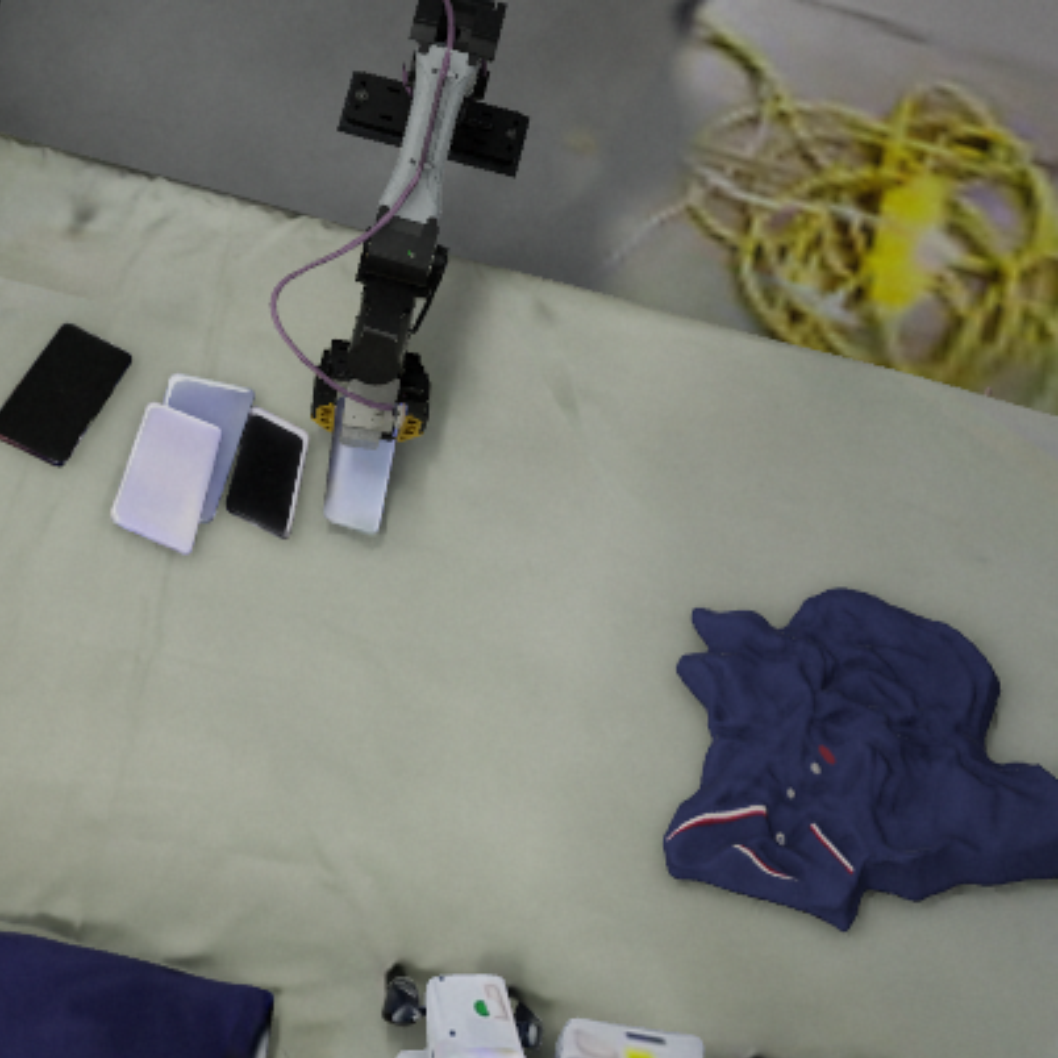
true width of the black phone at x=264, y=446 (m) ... 0.07
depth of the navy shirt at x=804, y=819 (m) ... 3.96
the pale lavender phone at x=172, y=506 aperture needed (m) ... 0.09
